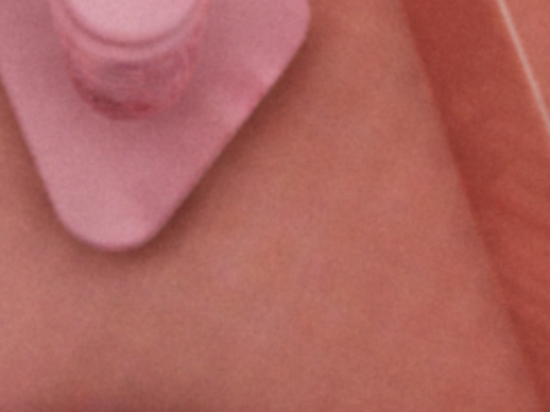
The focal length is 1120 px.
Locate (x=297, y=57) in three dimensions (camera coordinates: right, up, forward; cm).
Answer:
(0.3, 2.2, 17.0)

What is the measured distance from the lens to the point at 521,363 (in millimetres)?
171

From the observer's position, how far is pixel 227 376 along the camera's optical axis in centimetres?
16.5

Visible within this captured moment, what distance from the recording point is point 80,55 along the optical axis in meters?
0.122

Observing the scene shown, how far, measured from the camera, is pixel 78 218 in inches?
5.98

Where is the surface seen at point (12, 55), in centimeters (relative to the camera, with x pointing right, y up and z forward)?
(-3.7, 2.1, 15.3)

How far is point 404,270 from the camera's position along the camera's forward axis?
17.0 cm

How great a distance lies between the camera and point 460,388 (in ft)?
0.556

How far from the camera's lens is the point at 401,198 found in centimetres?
17.1

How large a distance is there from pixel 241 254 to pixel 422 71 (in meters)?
0.039

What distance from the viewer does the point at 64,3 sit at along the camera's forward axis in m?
0.111
